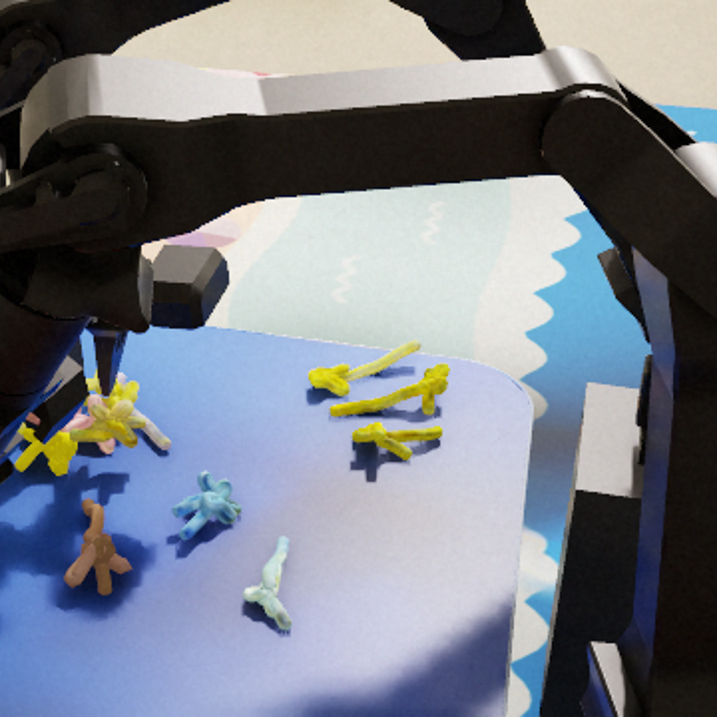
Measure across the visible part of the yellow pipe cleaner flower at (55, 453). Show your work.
Actual size ≈ 3.0 cm
Endpoints: (25, 450), (73, 455)
Size in the image = √((73 - 25)² + (455 - 450)²) = 48 px
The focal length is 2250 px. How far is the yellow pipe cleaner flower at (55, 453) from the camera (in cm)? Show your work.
Distance = focal length × actual size / size in the image = 2250 × 3.0 / 48 = 140.6 cm
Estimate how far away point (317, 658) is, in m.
1.27
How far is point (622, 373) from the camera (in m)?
2.01
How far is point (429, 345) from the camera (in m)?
2.06
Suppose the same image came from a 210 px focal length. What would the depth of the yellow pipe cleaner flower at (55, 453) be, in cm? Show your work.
Distance = focal length × actual size / size in the image = 210 × 3.0 / 48 = 13.1 cm
